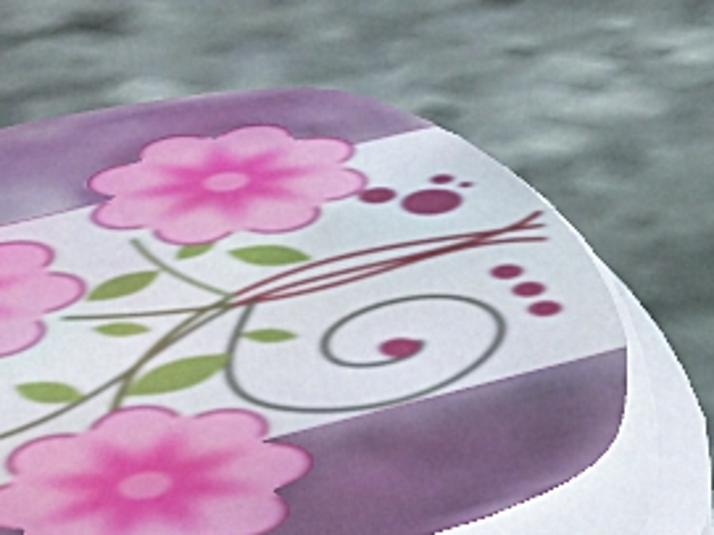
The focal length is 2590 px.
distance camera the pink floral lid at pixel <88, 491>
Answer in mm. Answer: 331 millimeters
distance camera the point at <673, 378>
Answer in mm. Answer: 368 millimeters
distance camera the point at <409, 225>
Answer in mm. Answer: 394 millimeters
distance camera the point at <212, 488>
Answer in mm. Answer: 329 millimeters
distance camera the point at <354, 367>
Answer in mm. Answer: 354 millimeters
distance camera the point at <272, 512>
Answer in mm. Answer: 322 millimeters
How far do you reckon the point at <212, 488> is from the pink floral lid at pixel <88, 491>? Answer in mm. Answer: 16 millimeters
